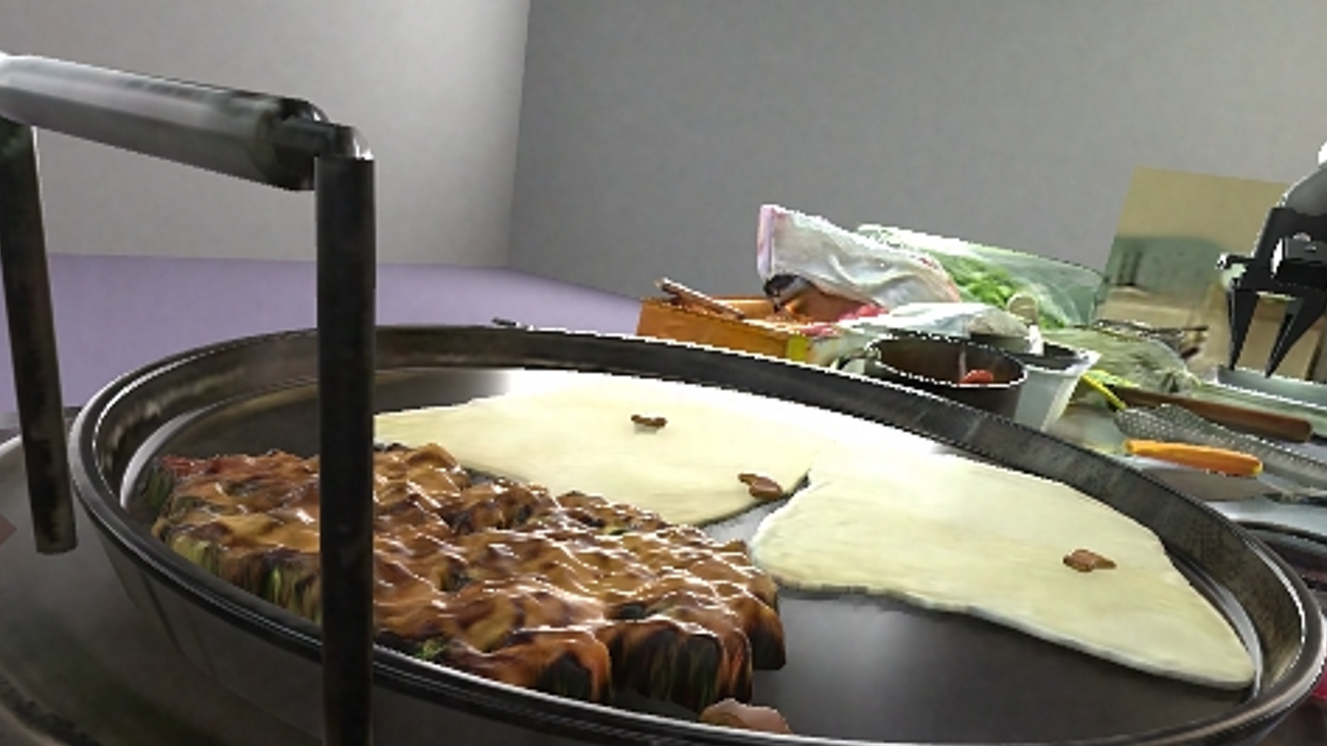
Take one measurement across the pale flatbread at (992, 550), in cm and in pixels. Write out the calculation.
Actual span ≈ 20.9 cm
Edges: (788, 502), (1205, 601)
Span in pixels = sqrt((1205 - 788)^2 + (601 - 502)^2) = 429 px
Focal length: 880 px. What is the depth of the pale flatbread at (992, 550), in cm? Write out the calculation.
Distance = focal length * actual span / span in pixels = 880 * 20.9 / 429 = 42.9 cm
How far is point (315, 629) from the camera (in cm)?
23.1
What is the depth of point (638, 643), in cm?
28.1
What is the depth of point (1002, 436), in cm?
66.7
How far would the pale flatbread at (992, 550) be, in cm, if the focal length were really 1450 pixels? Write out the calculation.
Distance = focal length * actual span / span in pixels = 1450 * 20.9 / 429 = 70.6 cm
